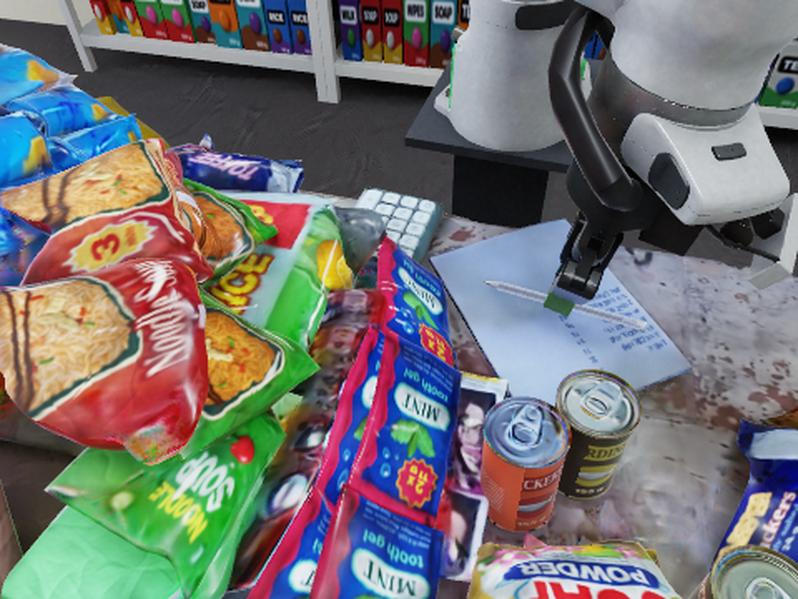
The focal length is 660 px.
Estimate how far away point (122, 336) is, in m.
0.355
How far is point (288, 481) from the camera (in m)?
0.408
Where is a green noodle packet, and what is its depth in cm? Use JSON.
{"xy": [147, 509], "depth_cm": 34.7}
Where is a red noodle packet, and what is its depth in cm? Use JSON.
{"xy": [150, 366], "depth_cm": 34.9}
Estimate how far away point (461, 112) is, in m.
0.749
